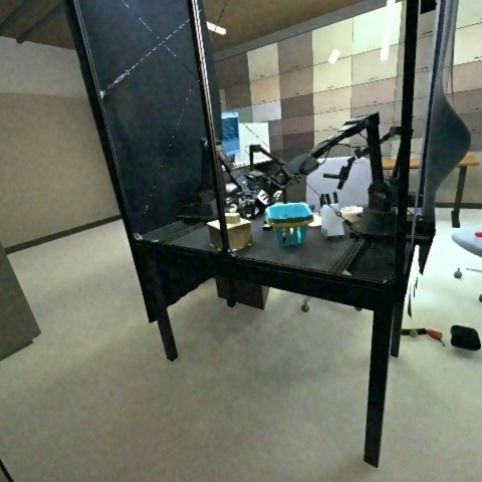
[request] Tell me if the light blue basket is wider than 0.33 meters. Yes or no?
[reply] No
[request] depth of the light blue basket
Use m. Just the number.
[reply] 1.26
